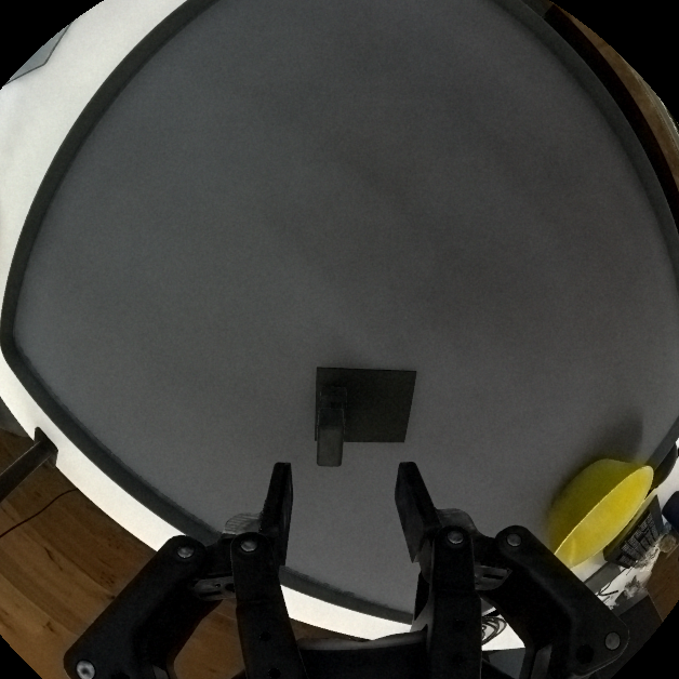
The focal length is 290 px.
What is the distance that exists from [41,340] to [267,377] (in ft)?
0.830

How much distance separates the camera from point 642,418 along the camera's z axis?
0.765 ft

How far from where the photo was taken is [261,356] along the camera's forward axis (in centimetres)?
19.9

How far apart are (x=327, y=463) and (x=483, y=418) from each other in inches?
5.51

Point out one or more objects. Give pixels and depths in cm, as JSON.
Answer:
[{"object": "dark square plate", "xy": [353, 391], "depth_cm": 20.5}, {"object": "yellow bowl", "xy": [581, 526], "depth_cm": 25.7}]

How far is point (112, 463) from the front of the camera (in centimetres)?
21.8

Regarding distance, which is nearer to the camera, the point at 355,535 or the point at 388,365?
the point at 388,365

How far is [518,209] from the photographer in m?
0.174

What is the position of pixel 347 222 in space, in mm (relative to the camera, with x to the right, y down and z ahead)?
(6, -75, 177)

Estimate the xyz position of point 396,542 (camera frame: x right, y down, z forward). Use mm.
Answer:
(64, 215, 256)

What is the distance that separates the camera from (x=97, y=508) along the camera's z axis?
1054 mm

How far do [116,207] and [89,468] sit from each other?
0.292 metres

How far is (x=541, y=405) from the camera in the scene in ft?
0.712

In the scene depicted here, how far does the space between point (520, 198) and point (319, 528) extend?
1.107 ft

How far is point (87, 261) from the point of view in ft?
0.567

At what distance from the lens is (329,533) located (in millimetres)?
249

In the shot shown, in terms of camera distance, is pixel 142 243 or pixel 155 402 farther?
pixel 155 402

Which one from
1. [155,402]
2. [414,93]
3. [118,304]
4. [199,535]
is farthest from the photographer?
[199,535]
